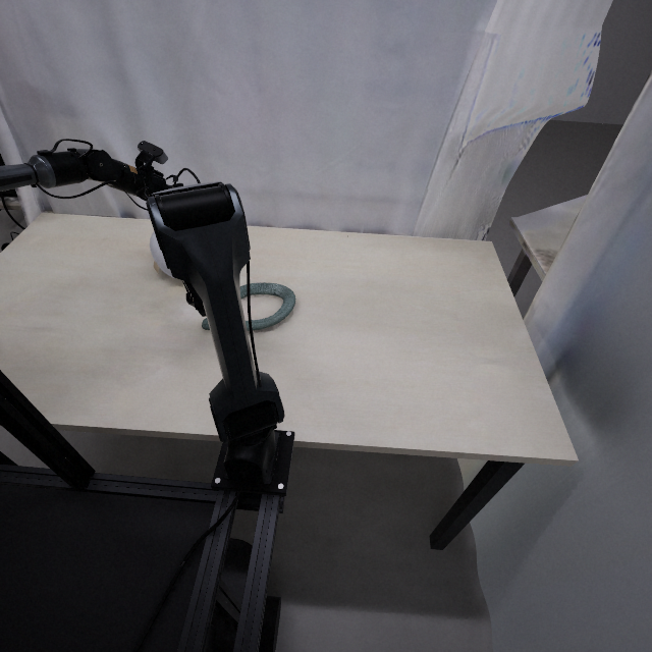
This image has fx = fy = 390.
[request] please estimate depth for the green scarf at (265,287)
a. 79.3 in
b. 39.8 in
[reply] b
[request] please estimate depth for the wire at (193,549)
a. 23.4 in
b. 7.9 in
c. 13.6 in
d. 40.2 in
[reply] a
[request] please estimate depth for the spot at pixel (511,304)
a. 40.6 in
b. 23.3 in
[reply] a
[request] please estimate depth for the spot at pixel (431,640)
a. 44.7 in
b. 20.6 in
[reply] a
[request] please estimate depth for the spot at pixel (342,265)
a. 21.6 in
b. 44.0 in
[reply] b
